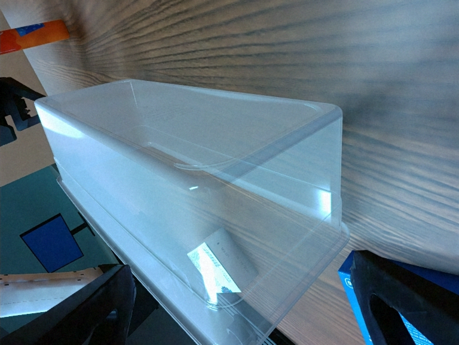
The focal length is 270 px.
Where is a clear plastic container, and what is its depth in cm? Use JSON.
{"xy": [224, 197], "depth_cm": 10.5}
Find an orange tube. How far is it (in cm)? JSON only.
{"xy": [23, 41], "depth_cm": 39.5}
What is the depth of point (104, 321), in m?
0.09
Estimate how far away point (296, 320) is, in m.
0.36
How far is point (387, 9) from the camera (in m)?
0.12
